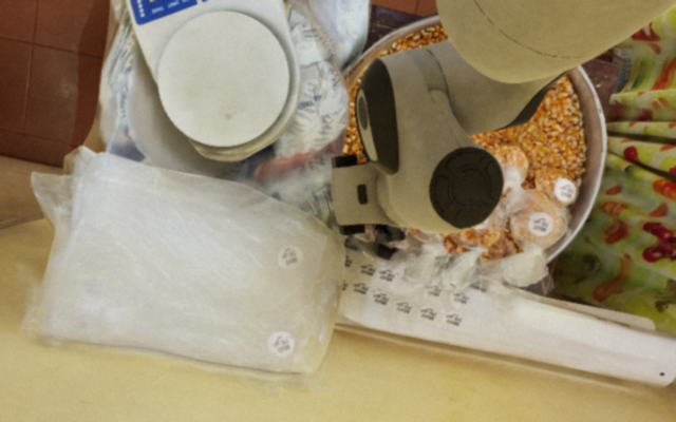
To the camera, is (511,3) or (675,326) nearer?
(511,3)

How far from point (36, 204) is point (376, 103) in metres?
0.964

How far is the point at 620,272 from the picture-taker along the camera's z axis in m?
1.118

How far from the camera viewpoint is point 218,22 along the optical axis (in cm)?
58.6

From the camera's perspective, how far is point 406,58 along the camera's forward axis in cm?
51.0

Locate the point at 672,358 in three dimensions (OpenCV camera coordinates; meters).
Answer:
(0.435, 0.192, 0.731)

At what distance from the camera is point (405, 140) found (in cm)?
50.0

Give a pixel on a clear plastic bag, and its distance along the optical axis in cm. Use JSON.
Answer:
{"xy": [202, 277], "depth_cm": 60.0}

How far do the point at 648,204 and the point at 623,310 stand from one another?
21.2 cm

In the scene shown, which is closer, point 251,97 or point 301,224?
point 251,97

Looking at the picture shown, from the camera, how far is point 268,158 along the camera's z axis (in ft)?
2.163

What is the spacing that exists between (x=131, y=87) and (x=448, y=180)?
0.397m

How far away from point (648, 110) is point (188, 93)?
1015 mm

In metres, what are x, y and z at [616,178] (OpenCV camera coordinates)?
(0.568, -0.066, 1.145)

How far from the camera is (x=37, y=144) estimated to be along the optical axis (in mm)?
1659

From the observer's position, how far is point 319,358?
25.03 inches

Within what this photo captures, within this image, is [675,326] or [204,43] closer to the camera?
[204,43]

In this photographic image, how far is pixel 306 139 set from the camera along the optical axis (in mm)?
668
